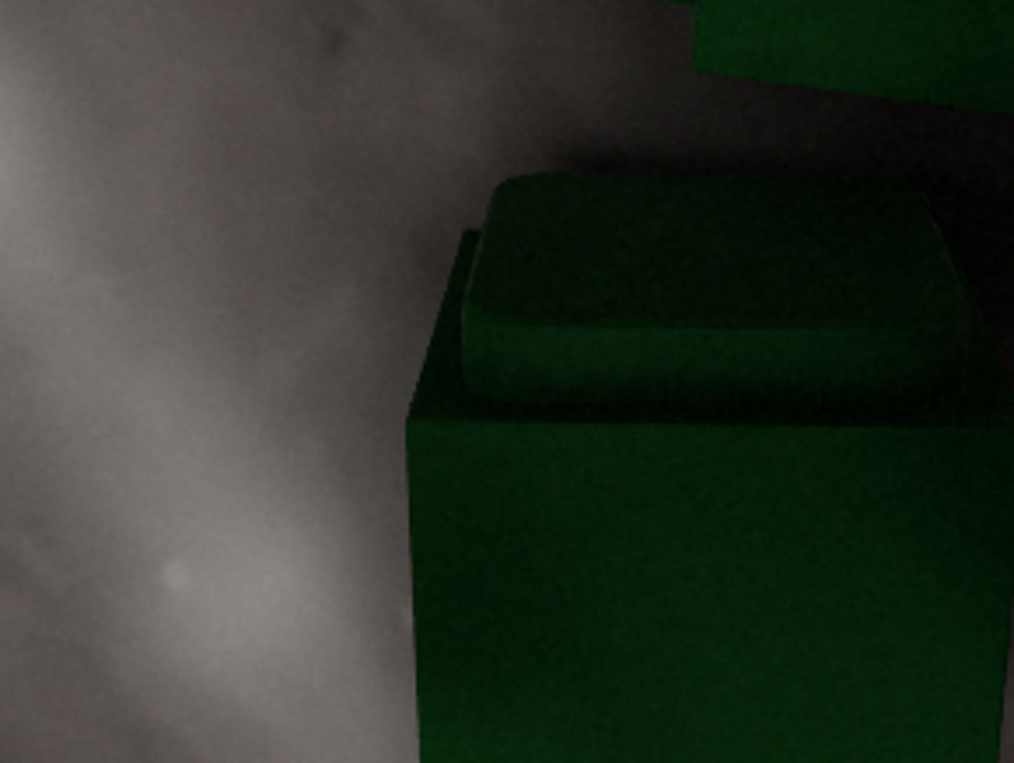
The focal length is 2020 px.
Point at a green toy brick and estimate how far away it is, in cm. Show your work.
Location: (729, 719)
Opposite edges: (413, 597), (1013, 604)
Span in the image = √((1013 − 413)² + (604 − 597)²) = 600 px
Physical span ≈ 3.2 cm
Distance from the camera = focal length × physical span ÷ span in the image = 2020 × 3.2 ÷ 600 = 10.8 cm
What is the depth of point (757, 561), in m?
0.106
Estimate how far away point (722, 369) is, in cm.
10.4
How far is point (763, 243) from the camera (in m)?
0.115
